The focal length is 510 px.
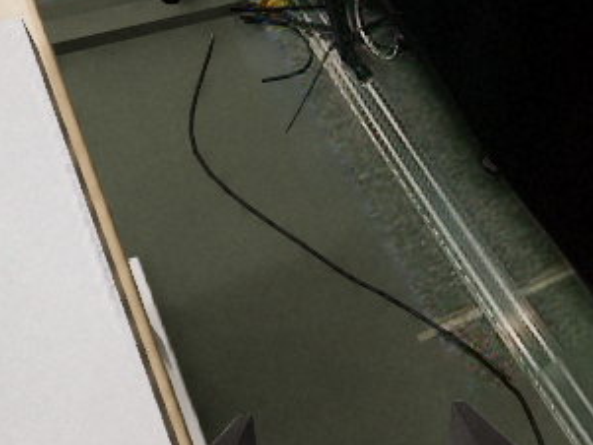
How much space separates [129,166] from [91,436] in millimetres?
920

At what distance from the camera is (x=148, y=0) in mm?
1286

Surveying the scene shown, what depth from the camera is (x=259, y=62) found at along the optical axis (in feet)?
4.14

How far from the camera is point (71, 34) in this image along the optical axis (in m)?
1.22

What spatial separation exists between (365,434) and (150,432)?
707 millimetres

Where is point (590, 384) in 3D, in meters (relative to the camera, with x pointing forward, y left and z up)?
(0.925, -0.569, -0.314)

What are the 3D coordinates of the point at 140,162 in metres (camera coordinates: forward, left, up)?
(1.115, 0.316, 0.121)

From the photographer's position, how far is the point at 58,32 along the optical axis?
1224 millimetres

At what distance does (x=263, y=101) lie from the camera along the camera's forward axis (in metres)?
1.21

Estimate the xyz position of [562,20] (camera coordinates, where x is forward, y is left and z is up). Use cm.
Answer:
(82.9, -44.0, 32.9)

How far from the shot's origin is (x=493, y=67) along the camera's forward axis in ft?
3.35

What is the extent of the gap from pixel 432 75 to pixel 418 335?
0.67 m

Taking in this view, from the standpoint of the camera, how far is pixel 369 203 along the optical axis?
1.09 m

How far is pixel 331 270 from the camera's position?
1.02 meters

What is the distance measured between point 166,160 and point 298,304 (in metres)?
0.42

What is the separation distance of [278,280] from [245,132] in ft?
1.17

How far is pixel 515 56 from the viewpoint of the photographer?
0.95 m
